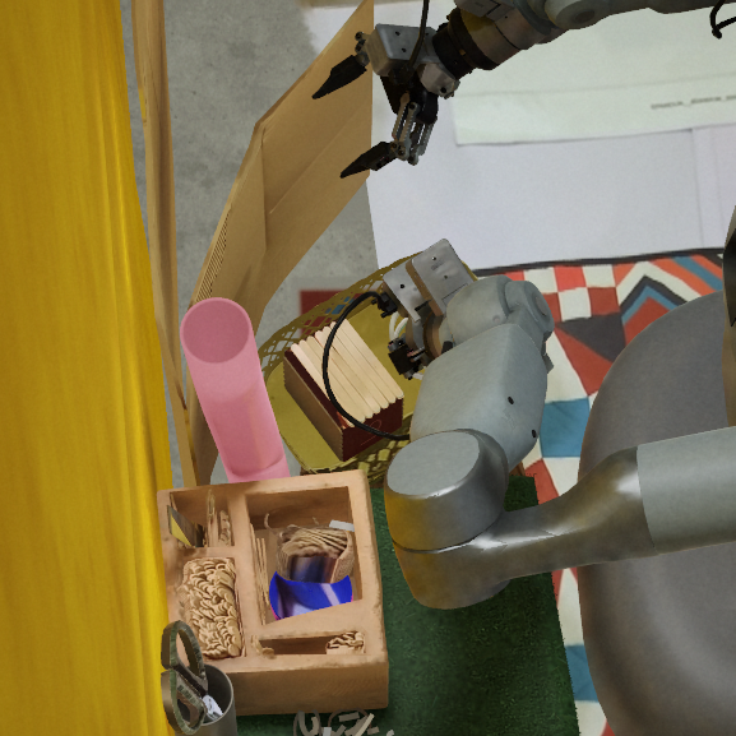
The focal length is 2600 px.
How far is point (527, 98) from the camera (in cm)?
304.6
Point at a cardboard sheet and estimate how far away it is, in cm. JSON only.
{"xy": [165, 300], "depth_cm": 255.3}
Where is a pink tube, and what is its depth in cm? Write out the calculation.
Location: (222, 356)
Edges: (199, 400), (264, 383)
Size in the image = sqrt((264 - 199)^2 + (400 - 383)^2) = 67 px
Actual size ≈ 5.9 cm
Depth = focal length * actual size / size in the image = 2600 * 5.9 / 67 = 229.0 cm
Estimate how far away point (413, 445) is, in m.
2.082
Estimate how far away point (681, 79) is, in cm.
306.0
